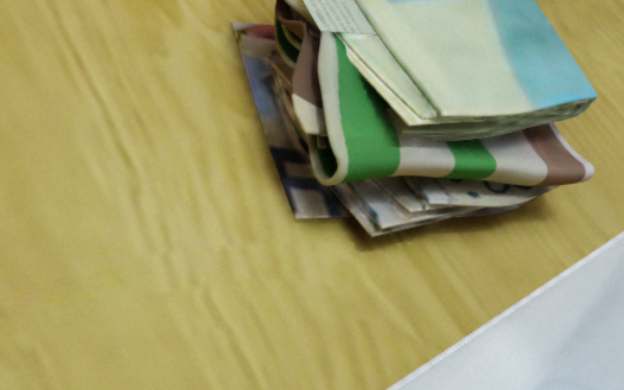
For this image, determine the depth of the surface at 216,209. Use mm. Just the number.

550

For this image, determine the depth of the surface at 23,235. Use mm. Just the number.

506

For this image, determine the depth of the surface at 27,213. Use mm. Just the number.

513

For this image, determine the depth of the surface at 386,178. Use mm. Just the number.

566

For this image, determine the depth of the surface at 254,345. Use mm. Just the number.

509

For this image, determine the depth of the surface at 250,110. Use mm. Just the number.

599

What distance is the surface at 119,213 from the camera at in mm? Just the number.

530

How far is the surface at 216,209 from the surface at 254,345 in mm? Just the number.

75

